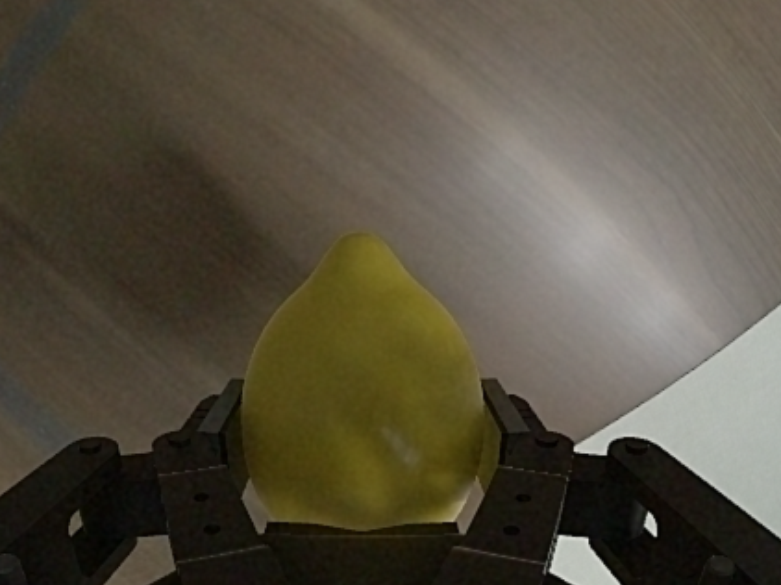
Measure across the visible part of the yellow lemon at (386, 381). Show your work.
Real size ≈ 5.5 cm
Edge pixels: (244, 381), (480, 381)
Size in pixels = 480 − 244 = 236 px
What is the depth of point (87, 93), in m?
0.22
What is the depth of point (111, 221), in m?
0.23
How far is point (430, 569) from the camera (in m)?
0.07
